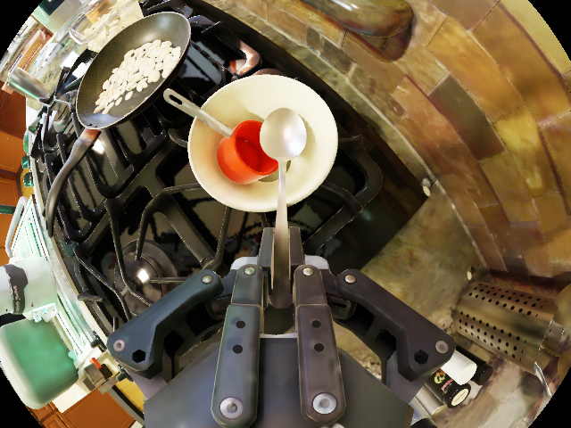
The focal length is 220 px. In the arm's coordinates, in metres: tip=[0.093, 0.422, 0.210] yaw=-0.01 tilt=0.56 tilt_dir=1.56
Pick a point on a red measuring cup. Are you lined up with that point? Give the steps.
Red measuring cup: pixel (234, 160)
Going straight down, the gripper lands at: (283, 234)
Error right in the picture ≈ -0.039 m
Error up in the picture ≈ 0.060 m
Picture right, in the arm's axes = (cos(yaw), sin(yaw)) = (cos(-0.01), sin(-0.01)) = (1.000, -0.010)
Picture up, in the arm's axes = (-sin(yaw), cos(yaw)) = (0.010, 1.000)
Move = error right * picture right + error up * picture up = -0.039 * (1.000, -0.010) + 0.060 * (0.010, 1.000) = (-0.038, 0.060) m
Goal = tip + move = (0.093, 0.422) + (-0.038, 0.060) = (0.055, 0.482) m
Distance to move = sqrt((-0.038)^2 + 0.060^2) = 0.071 m
Lined up (within 0.02 m)? 0.071 >= 0.02, so no
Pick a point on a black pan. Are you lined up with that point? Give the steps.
Black pan: pixel (171, 27)
Going straight down, the gripper lands at: (283, 234)
Error right in the picture ≈ -0.165 m
Error up in the picture ≈ 0.296 m
Picture right, in the arm's axes = (cos(yaw), sin(yaw)) = (cos(-0.01), sin(-0.01)) = (1.000, -0.010)
Picture up, in the arm's axes = (-sin(yaw), cos(yaw)) = (0.010, 1.000)
Move = error right * picture right + error up * picture up = -0.165 * (1.000, -0.010) + 0.296 * (0.010, 1.000) = (-0.162, 0.298) m
Goal = tip + move = (0.093, 0.422) + (-0.162, 0.298) = (-0.069, 0.720) m
Distance to move = sqrt((-0.162)^2 + 0.298^2) = 0.339 m
Lined up (within 0.02 m)? 0.339 >= 0.02, so no
